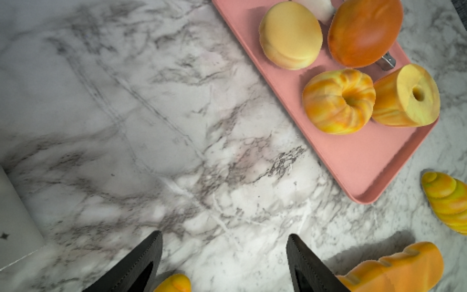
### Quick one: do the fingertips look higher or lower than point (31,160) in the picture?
Lower.

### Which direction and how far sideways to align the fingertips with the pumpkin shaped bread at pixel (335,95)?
Right: 0.131 m.

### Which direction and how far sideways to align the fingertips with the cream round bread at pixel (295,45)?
Right: 0.079 m.

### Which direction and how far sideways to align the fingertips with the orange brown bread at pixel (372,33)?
Right: 0.186 m.

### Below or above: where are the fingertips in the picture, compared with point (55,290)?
Above.

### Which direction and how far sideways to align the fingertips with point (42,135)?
Left: 0.179 m.

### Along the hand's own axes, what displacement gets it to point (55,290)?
Left: 0.153 m, down: 0.083 m and forward: 0.013 m.

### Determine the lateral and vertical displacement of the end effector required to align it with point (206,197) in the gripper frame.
Left: 0.026 m and down: 0.034 m.

